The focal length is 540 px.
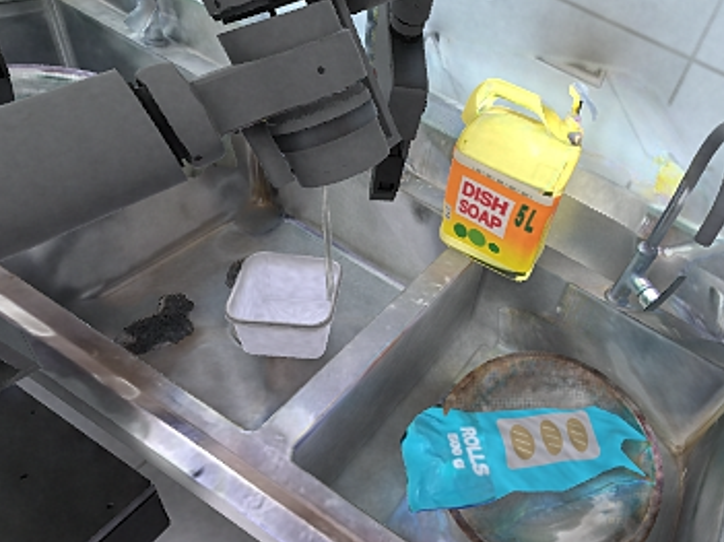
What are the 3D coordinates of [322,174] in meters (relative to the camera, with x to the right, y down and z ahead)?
(-0.020, -0.069, 0.410)

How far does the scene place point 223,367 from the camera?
3.506ft

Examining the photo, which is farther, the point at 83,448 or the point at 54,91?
the point at 83,448

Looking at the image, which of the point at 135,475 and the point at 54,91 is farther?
the point at 135,475

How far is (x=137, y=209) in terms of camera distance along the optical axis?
3.687ft

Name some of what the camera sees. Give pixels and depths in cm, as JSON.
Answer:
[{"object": "white plastic tub", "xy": [271, 306], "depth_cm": 116.6}, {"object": "blue food bag", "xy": [465, 439], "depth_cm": 85.3}, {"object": "yellow detergent jug", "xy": [483, 188], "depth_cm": 82.9}]

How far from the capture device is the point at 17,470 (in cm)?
108.6

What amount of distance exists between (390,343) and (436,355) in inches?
10.51

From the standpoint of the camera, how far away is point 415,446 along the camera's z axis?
83.1cm

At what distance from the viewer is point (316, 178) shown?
1.360ft

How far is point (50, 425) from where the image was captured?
44.99 inches

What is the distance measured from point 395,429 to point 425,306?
0.823ft

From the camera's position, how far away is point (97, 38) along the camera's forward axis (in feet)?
4.669

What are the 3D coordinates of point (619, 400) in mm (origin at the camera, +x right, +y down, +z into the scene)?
(475, 242, 906)

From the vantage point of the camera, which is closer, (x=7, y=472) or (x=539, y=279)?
(x=539, y=279)

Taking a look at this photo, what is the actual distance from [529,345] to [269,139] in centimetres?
80.7

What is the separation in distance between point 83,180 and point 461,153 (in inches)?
22.43

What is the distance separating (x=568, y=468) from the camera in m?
0.841
